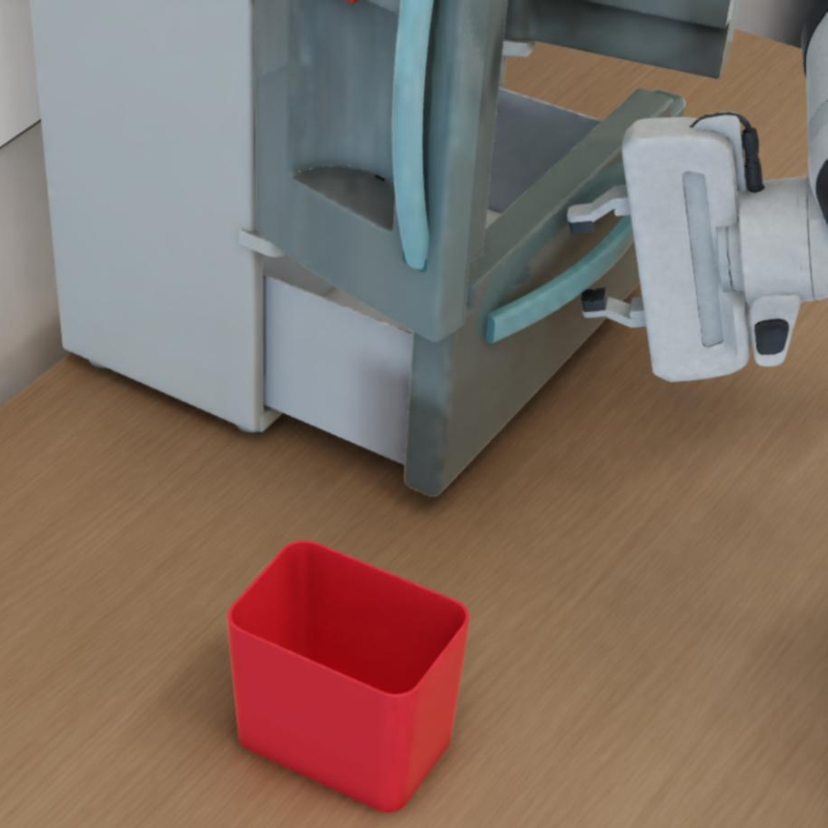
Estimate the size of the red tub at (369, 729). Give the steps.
Physical span ≈ 14.5 cm
Opposite edges: (299, 773), (383, 570)
Span in the image = √((383 - 299)² + (773 - 570)²) = 220 px
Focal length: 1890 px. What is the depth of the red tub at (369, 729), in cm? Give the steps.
Distance = focal length · physical span / span in the image = 1890 · 14.5 / 220 = 124.6 cm
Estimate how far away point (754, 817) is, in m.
1.221
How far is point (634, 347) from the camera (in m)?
1.579
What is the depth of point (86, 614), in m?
1.364
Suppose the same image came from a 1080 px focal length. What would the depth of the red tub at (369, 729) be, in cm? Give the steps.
Distance = focal length · physical span / span in the image = 1080 · 14.5 / 220 = 71.2 cm
